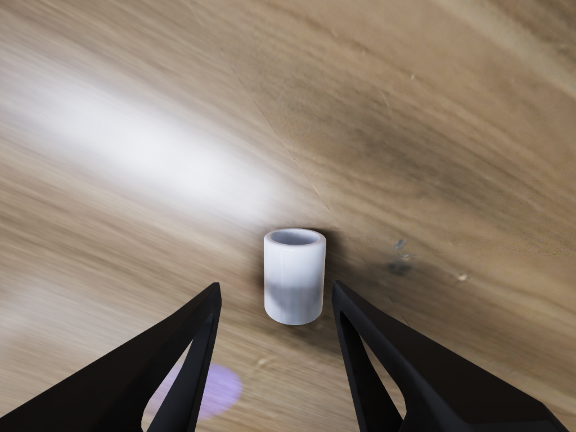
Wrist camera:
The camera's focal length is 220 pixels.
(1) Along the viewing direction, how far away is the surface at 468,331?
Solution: 0.155 m.
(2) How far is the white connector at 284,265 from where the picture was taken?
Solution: 0.104 m.
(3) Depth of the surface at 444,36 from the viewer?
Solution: 0.113 m.
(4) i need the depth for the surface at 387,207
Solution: 0.133 m.
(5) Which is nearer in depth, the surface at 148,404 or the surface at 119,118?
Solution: The surface at 119,118.
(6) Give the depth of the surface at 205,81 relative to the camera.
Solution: 0.114 m.
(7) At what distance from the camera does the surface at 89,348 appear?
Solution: 0.148 m.
